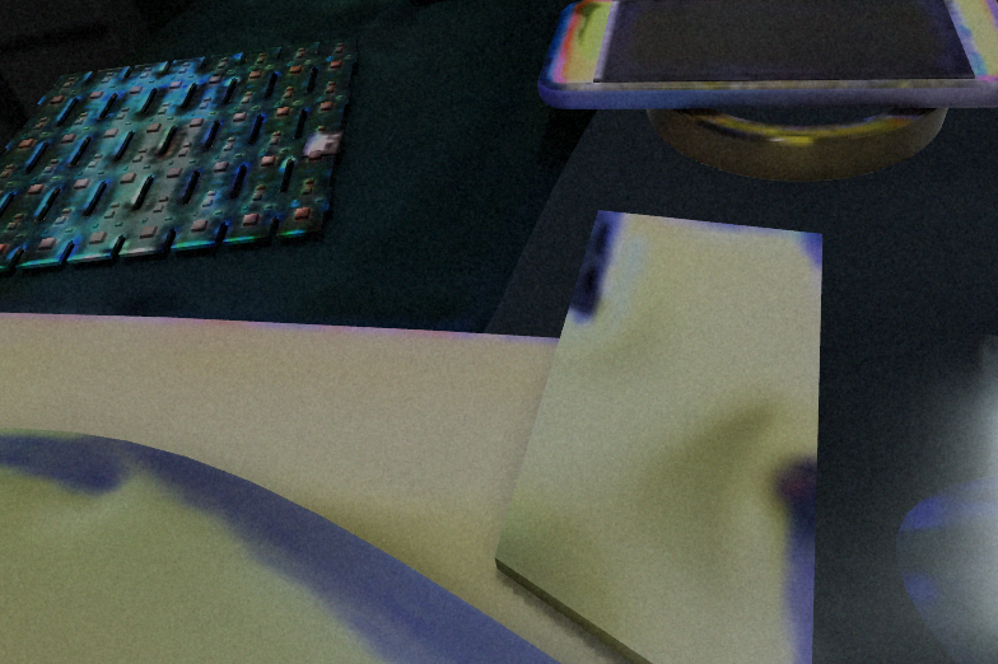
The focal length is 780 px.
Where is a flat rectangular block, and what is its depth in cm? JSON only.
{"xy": [604, 505], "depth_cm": 15.5}
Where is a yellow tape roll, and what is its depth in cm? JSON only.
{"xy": [719, 140], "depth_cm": 23.3}
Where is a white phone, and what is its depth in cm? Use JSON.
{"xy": [788, 36], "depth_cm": 24.6}
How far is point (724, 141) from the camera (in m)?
0.232
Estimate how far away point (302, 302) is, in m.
0.223
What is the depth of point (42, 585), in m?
0.134
